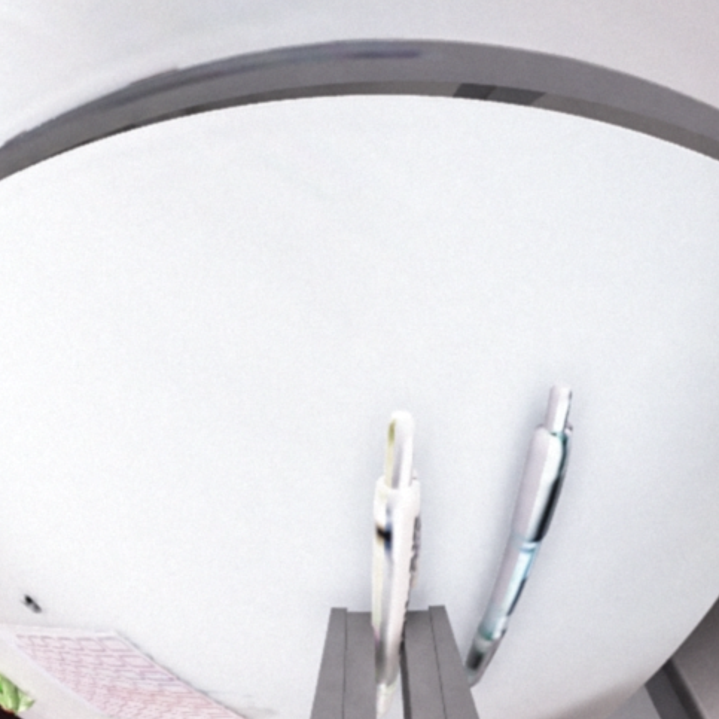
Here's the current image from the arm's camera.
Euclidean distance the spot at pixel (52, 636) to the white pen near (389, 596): 21.3 centimeters
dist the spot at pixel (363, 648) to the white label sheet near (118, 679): 18.9 centimeters
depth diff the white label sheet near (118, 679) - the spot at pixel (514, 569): 5.1 centimeters
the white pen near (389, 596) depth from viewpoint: 8.0 centimeters
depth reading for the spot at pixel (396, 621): 8.4 centimeters
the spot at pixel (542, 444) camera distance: 7.7 centimeters
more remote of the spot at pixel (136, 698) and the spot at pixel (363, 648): the spot at pixel (136, 698)
